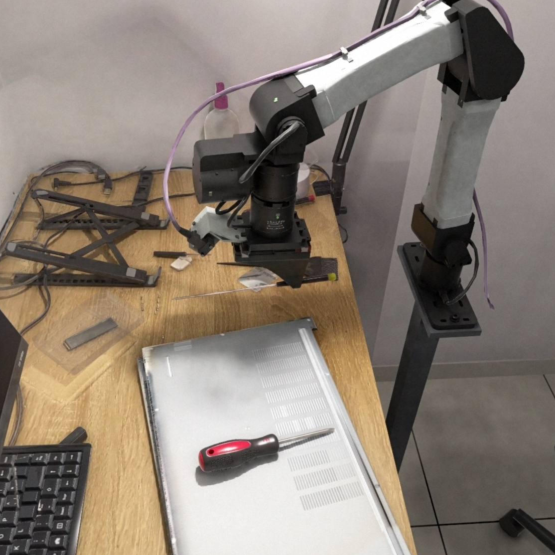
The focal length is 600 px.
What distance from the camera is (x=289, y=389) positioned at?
795 mm

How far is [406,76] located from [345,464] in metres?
0.455

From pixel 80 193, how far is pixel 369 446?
747 millimetres

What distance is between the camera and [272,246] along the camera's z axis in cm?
77.0

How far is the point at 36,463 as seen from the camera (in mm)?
701

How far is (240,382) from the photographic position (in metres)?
0.801

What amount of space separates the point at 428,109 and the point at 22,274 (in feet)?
2.707

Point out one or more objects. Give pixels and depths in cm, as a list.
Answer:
- dark grey rectangular strip (83, 335): 88.7 cm
- black laptop stand (135, 275): 96.4 cm
- clear plastic packaging (57, 332): 89.4 cm

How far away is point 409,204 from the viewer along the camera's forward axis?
1365 millimetres

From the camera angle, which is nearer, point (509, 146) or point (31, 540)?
point (31, 540)

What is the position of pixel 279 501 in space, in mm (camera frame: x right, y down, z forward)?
(3, 253, 677)

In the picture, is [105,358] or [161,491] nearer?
[161,491]

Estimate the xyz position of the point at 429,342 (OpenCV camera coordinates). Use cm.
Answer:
(26.6, 11.4, 105.4)

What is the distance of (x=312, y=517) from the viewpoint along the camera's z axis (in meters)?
0.663

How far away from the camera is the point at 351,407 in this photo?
80.6 centimetres

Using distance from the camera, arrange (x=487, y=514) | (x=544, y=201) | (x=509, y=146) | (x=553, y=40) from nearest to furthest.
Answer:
(x=553, y=40) → (x=509, y=146) → (x=544, y=201) → (x=487, y=514)

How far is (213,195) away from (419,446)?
1.163 metres

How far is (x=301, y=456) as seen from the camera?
2.360 feet
